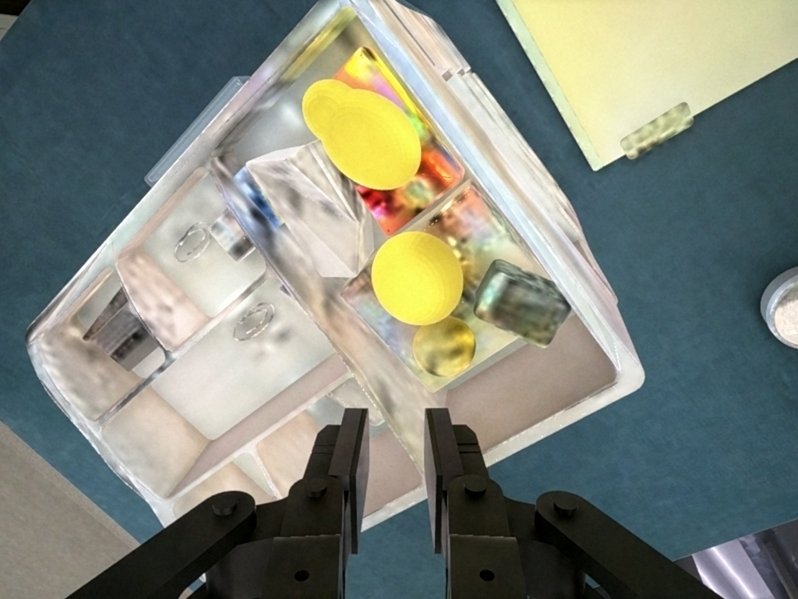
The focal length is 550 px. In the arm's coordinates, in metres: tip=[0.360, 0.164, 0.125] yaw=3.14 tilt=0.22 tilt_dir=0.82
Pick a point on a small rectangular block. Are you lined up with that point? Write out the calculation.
Small rectangular block: pixel (506, 287)
Spot straight below the gripper: (416, 358)
Offset right in the picture: about 0.030 m
Offset up in the picture: about 0.031 m
Picture right, in the arm's axes = (cos(yaw), sin(yaw)) = (cos(3.14), sin(3.14)) = (-1.000, 0.002)
Picture up, in the arm's axes = (-sin(yaw), cos(yaw)) = (-0.002, -1.000)
Move = offset right * picture right + offset up * picture up = 0.030 * (-1.000, 0.002) + 0.031 * (-0.002, -1.000) = (-0.030, -0.031) m
Target = tip + move = (0.360, 0.164) + (-0.030, -0.031) = (0.330, 0.133) m
Distance to move = sqrt((-0.030)^2 + (-0.031)^2) = 0.043 m
Lined up (within 0.02 m)? 0.043 >= 0.02, so no
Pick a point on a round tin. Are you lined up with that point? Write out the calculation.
Round tin: pixel (767, 293)
Spot straight below the gripper: (416, 358)
Offset right in the picture: about 0.227 m
Offset up in the picture: about -0.055 m (measured in the arm's xy plane; from this camera angle, the point appears above the landing spot)
Picture right, in the arm's axes = (cos(yaw), sin(yaw)) = (cos(3.14), sin(3.14)) = (-1.000, 0.002)
Picture up, in the arm's axes = (-sin(yaw), cos(yaw)) = (-0.002, -1.000)
Move = offset right * picture right + offset up * picture up = 0.227 * (-1.000, 0.002) + (-0.055) * (-0.002, -1.000) = (-0.227, 0.055) m
Target = tip + move = (0.360, 0.164) + (-0.227, 0.055) = (0.133, 0.219) m
Distance to move = sqrt((-0.227)^2 + 0.055^2) = 0.234 m
Lined up (within 0.02 m)? 0.234 >= 0.02, so no
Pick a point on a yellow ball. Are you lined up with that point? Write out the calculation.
Yellow ball: pixel (418, 261)
Spot straight below the gripper: (416, 358)
Offset right in the picture: about 0.001 m
Offset up in the picture: about 0.042 m
Picture right, in the arm's axes = (cos(yaw), sin(yaw)) = (cos(3.14), sin(3.14)) = (-1.000, 0.002)
Picture up, in the arm's axes = (-sin(yaw), cos(yaw)) = (-0.002, -1.000)
Move = offset right * picture right + offset up * picture up = 0.001 * (-1.000, 0.002) + 0.042 * (-0.002, -1.000) = (-0.001, -0.042) m
Target = tip + move = (0.360, 0.164) + (-0.001, -0.042) = (0.359, 0.122) m
Distance to move = sqrt((-0.001)^2 + (-0.042)^2) = 0.042 m
Lined up (within 0.02 m)? 0.042 >= 0.02, so no
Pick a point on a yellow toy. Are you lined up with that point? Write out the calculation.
Yellow toy: pixel (377, 158)
Spot straight below the gripper: (416, 358)
Offset right in the picture: about -0.012 m
Offset up in the picture: about 0.075 m
Picture right, in the arm's axes = (cos(yaw), sin(yaw)) = (cos(3.14), sin(3.14)) = (-1.000, 0.002)
Picture up, in the arm's axes = (-sin(yaw), cos(yaw)) = (-0.002, -1.000)
Move = offset right * picture right + offset up * picture up = -0.012 * (-1.000, 0.002) + 0.075 * (-0.002, -1.000) = (0.012, -0.075) m
Target = tip + move = (0.360, 0.164) + (0.012, -0.075) = (0.372, 0.089) m
Distance to move = sqrt(0.012^2 + (-0.075)^2) = 0.076 m
Lined up (within 0.02 m)? 0.076 >= 0.02, so no
